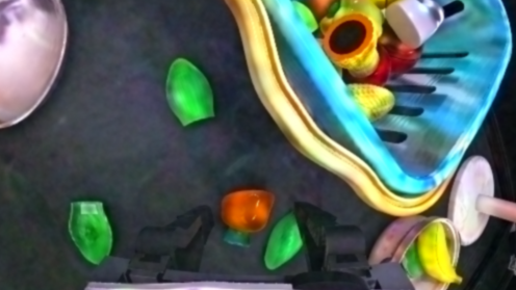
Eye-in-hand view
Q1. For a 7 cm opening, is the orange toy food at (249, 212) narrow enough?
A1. yes

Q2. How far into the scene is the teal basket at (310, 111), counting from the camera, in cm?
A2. 13.2 cm

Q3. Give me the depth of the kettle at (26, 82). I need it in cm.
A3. 14.0 cm

